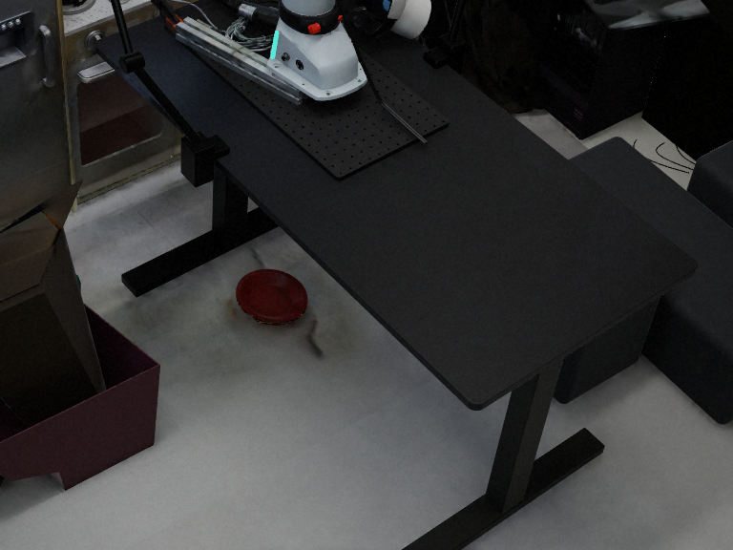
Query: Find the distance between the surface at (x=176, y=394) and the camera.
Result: About 3.47 m
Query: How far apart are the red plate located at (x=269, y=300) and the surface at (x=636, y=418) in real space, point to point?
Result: About 0.93 m
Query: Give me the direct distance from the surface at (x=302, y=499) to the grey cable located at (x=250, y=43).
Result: About 1.00 m
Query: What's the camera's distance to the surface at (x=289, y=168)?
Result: About 2.99 m
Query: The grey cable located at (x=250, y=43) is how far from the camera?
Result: About 3.20 m
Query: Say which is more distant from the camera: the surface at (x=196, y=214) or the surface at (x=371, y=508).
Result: The surface at (x=196, y=214)
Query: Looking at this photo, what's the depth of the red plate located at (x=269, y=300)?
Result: About 3.66 m
